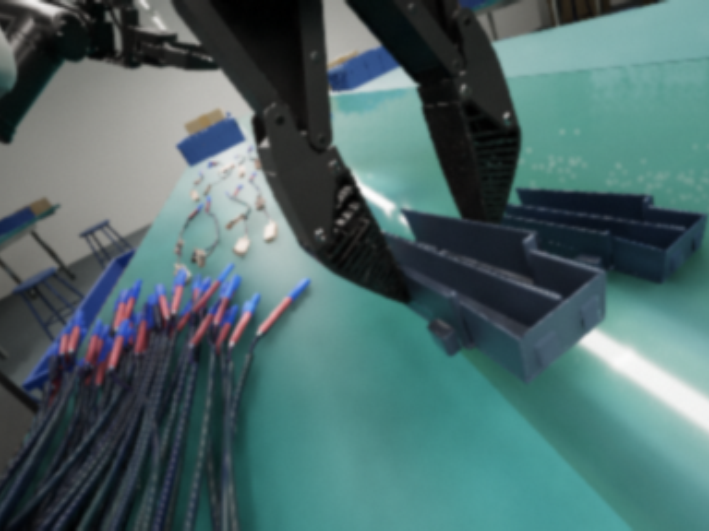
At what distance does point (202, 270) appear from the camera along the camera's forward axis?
571 millimetres

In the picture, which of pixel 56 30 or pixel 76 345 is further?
pixel 56 30

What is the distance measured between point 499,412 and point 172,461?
17.5cm

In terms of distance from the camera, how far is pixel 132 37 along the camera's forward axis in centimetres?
75.0

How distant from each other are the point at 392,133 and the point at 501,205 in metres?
0.656

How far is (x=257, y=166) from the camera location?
3.498 ft

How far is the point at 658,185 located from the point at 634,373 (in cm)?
18.2

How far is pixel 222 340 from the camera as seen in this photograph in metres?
0.361

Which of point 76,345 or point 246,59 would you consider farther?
point 76,345

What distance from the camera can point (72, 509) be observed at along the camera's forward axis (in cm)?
23.0

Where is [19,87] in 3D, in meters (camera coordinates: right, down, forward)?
(-0.507, -0.270, 0.651)

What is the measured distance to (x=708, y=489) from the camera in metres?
0.137

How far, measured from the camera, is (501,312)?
164 millimetres

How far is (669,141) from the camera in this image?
0.341 metres

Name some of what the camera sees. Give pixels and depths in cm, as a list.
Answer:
- dark plastic housing [482,275]: 16.0 cm
- tangled black cables [163,515]: 19.8 cm
- piled black cables [34,458]: 25.3 cm

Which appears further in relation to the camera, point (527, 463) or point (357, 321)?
point (357, 321)

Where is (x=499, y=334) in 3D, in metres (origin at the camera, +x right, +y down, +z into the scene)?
(0.047, 0.022, 0.131)

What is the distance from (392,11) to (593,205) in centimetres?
20.4
